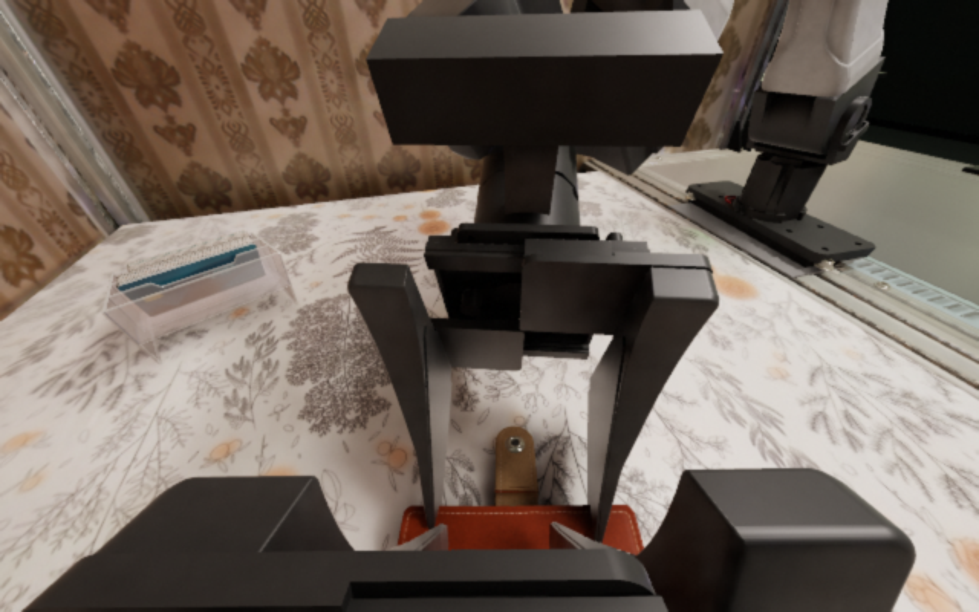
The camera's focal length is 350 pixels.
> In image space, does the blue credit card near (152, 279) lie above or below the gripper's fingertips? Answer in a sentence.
The blue credit card near (152, 279) appears above the gripper's fingertips in the picture.
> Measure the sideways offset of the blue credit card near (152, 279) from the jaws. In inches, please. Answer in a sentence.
The left/right gap between the gripper fingers and the blue credit card near (152, 279) measures 9 inches to the left.
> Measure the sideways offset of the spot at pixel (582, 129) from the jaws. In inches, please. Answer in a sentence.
The left/right gap between the gripper fingers and the spot at pixel (582, 129) measures 1 inch to the right.
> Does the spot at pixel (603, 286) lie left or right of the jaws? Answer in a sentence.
Relative to my fingers, the spot at pixel (603, 286) is on my right.
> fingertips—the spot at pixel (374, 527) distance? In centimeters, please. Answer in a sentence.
The spot at pixel (374, 527) lies roughly 7 centimeters from the fingertips.
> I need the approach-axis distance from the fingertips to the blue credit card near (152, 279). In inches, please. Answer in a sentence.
Along where the gripper points, the separation between its tips and the blue credit card near (152, 279) is 5 inches.
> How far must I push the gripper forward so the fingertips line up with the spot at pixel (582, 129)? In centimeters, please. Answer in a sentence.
Measured along the approach axis, the fingertips are short of the spot at pixel (582, 129) by 1 centimeter.
